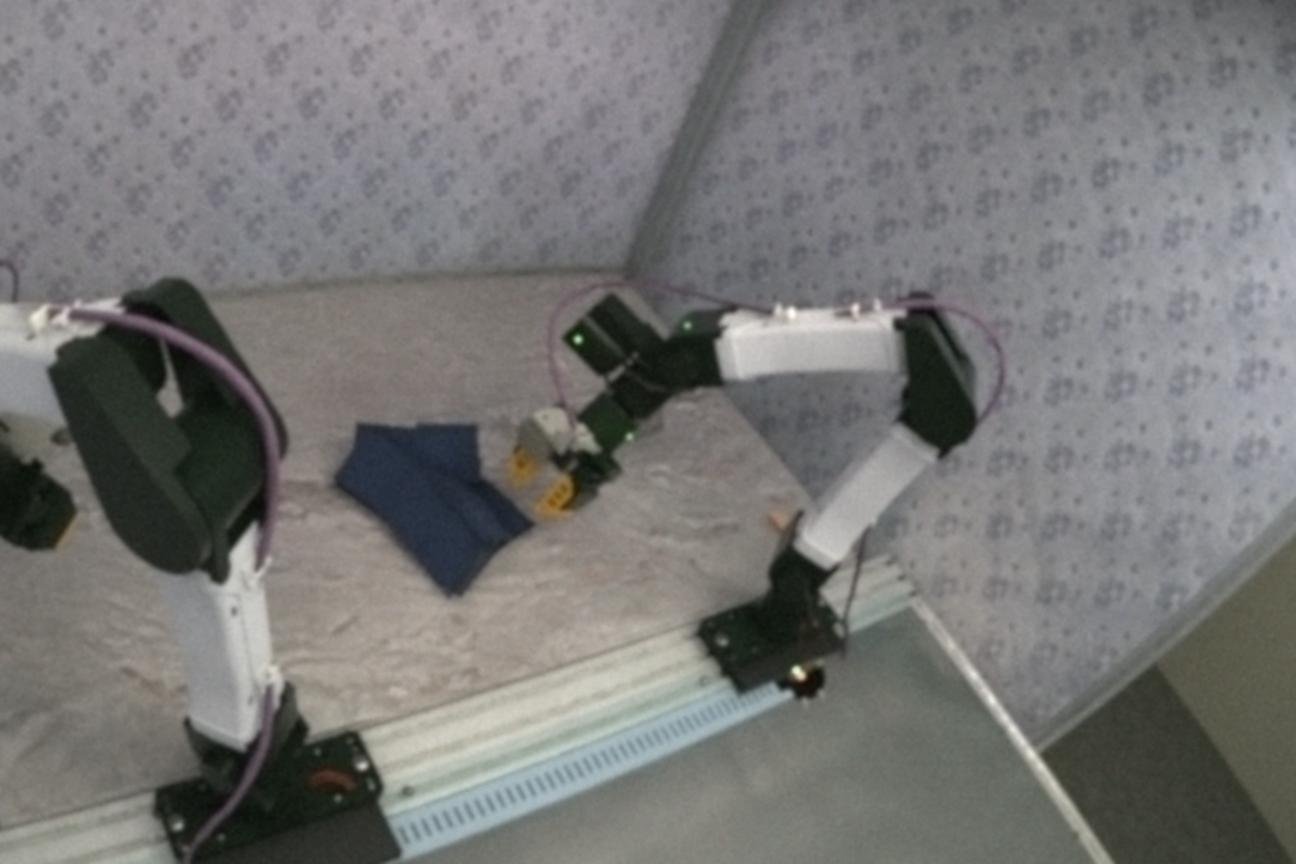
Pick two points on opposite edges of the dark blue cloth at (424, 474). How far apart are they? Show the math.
Actual span ~ 20.7 cm
Endpoints: (376, 424), (499, 550)
Span in pixels = sqrt((499 - 376)**2 + (550 - 424)**2) = 176 px
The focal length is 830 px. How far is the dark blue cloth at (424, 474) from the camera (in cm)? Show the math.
Distance from the camera = focal length * actual span / span in pixels = 830 * 20.7 / 176 = 97.6 cm
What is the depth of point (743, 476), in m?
1.199
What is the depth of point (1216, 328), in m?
0.722
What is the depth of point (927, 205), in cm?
100.5
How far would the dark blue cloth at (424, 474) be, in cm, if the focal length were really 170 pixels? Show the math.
Distance from the camera = focal length * actual span / span in pixels = 170 * 20.7 / 176 = 20.0 cm
